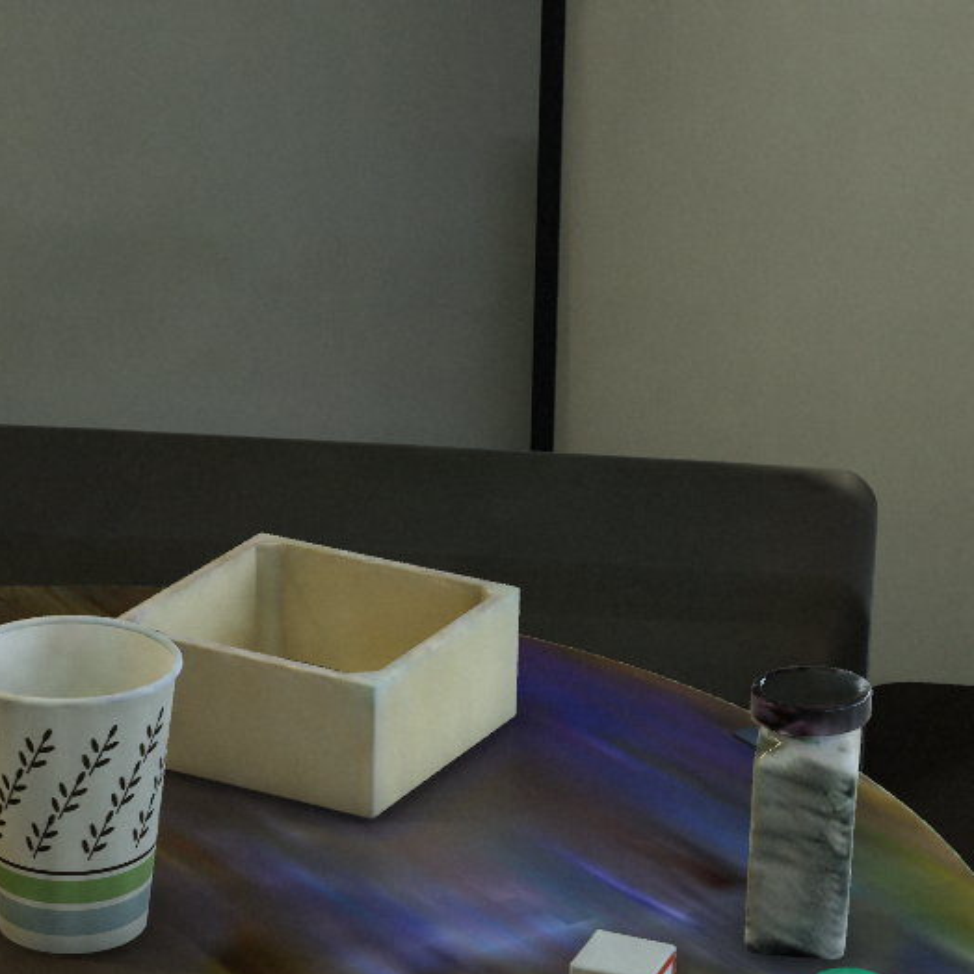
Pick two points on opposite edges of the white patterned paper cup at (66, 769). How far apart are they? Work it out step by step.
True size ≈ 13.4 cm
Edges: (66, 615), (66, 953)
Apparent size = 953 - 615 = 338 px
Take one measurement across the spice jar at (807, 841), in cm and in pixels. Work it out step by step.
True size ≈ 4.0 cm
Edges: (749, 837), (852, 845)
Apparent size = √((852 - 749)² + (845 - 837)²) = 103 px
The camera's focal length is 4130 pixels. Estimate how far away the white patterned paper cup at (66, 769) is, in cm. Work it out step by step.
Depth = focal length · true size / apparent size = 4130 · 13.4 / 338 = 163.7 cm
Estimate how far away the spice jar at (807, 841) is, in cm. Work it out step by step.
Depth = focal length · true size / apparent size = 4130 · 4.0 / 103 = 160.4 cm
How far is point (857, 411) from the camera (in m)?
3.21
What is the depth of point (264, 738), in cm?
174.0
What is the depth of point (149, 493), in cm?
292.0
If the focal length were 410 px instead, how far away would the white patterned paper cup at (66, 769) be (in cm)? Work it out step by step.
Depth = focal length · true size / apparent size = 410 · 13.4 / 338 = 16.3 cm
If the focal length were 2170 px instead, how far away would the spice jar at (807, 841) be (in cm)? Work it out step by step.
Depth = focal length · true size / apparent size = 2170 · 4.0 / 103 = 84.3 cm
